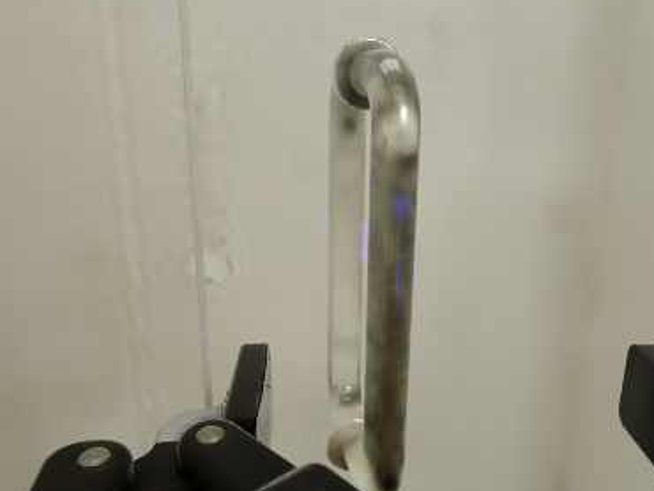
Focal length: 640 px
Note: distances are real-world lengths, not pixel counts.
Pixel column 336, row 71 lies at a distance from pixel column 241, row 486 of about 235 mm.
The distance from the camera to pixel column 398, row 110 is 256 mm.
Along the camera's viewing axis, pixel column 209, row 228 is 1086 mm out.
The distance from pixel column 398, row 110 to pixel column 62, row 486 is 196 mm.
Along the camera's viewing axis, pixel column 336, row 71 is 299 mm out.
